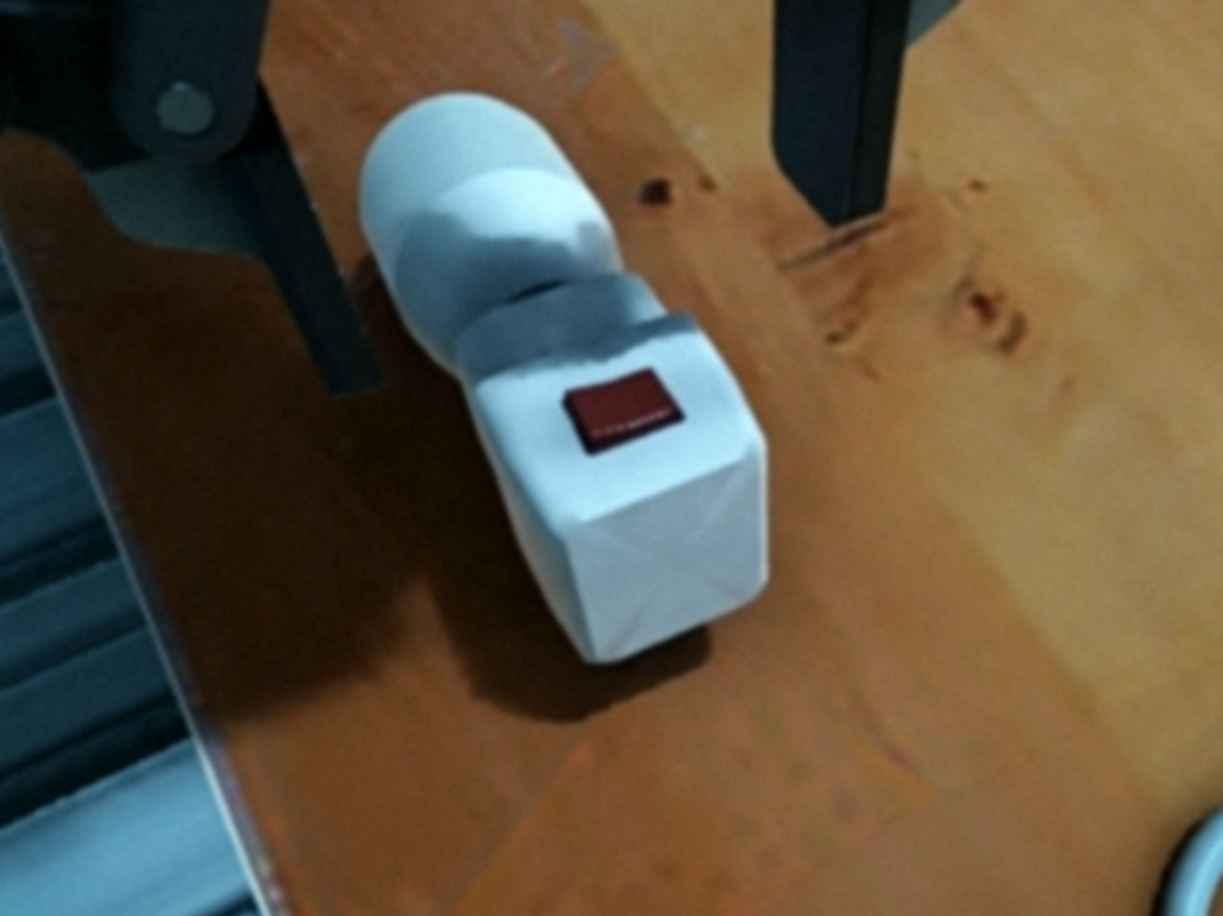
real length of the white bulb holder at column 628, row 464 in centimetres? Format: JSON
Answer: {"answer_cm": 6.5}
